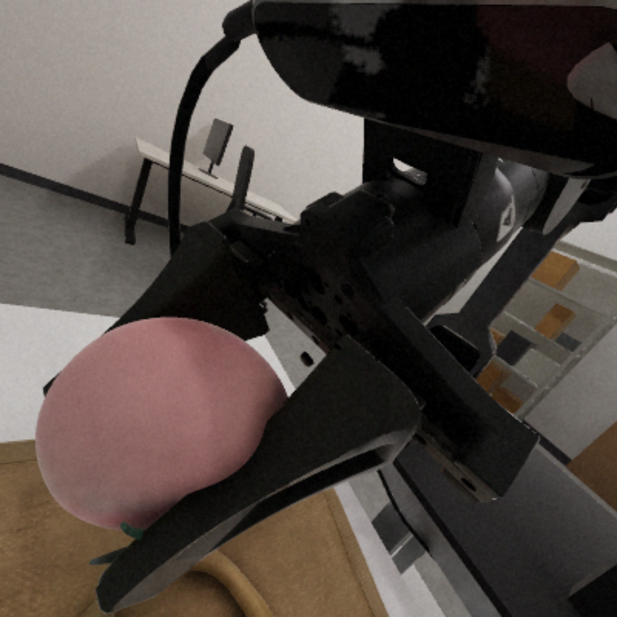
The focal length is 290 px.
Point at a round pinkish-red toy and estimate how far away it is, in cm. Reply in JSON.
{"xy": [102, 465], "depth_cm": 5.4}
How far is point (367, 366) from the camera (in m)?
0.065
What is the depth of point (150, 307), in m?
0.094
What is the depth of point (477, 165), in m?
0.078
